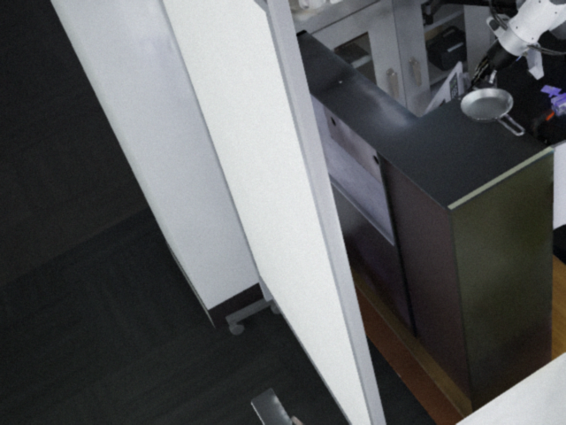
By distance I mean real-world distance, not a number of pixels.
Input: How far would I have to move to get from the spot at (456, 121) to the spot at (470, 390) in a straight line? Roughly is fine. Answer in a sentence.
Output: It's about 3 ft.
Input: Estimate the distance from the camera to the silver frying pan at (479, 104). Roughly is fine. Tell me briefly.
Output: Roughly 6 ft from the viewpoint.
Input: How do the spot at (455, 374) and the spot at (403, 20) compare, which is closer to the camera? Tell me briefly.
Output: The spot at (455, 374), by the look of it.
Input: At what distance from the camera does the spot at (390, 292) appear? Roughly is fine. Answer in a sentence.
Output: I'd estimate 8 ft.
